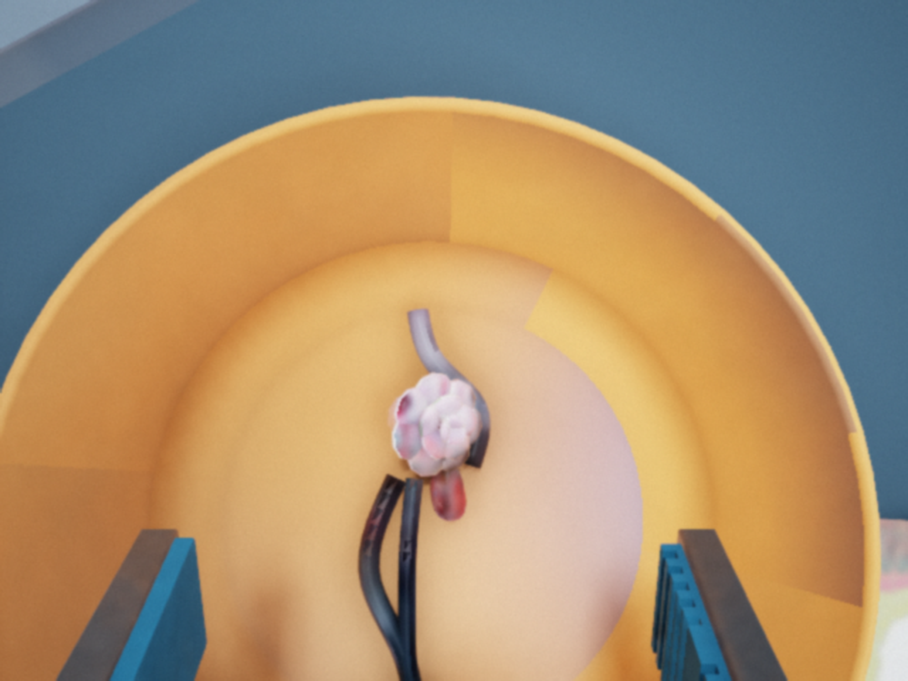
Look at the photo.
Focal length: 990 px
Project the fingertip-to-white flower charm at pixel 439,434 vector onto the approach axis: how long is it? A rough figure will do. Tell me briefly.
About 8 cm along the axis.
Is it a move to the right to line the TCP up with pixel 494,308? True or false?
true
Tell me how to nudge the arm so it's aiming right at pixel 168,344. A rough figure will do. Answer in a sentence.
Move 6 cm to the left and 1 cm up to align with pixel 168,344.
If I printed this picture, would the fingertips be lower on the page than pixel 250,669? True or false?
False.
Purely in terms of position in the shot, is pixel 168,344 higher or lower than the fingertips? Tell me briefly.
Pixel 168,344 is higher in the shot.
